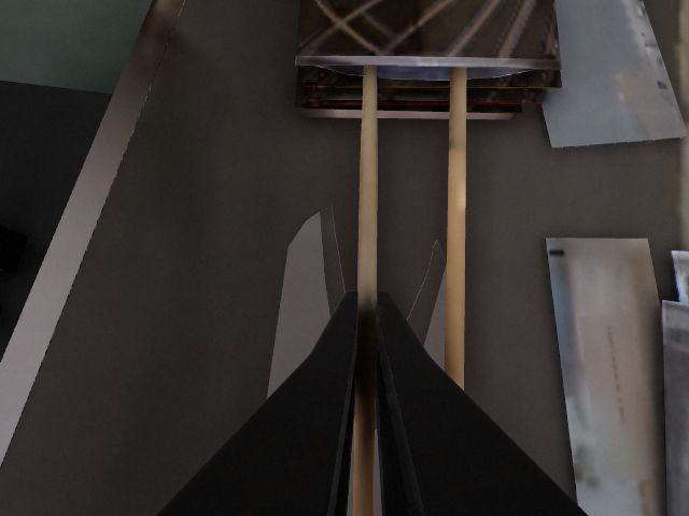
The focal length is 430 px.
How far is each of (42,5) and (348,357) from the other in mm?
1301

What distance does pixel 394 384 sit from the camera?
0.068 metres

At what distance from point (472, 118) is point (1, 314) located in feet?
2.049

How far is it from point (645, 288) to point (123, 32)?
1.144m

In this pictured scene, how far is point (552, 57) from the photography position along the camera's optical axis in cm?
12.5

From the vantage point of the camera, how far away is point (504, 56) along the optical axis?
0.125m

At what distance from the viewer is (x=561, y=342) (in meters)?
0.131

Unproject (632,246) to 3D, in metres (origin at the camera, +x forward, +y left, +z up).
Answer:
(0.139, -0.094, 0.004)

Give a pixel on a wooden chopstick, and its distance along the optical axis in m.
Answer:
(460, 88), 0.127 m

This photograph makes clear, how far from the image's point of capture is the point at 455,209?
0.119 metres

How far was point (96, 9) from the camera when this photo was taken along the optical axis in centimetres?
98.2

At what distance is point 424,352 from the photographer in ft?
0.254

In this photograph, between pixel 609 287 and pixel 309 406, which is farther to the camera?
pixel 609 287

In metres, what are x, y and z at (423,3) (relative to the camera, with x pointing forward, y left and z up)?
(0.130, -0.024, 0.078)

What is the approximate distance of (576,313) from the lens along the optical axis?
0.133m

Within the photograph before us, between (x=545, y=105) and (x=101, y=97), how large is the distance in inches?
25.86

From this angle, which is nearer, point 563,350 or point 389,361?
point 389,361

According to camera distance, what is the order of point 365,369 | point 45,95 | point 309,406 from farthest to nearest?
point 45,95 → point 365,369 → point 309,406
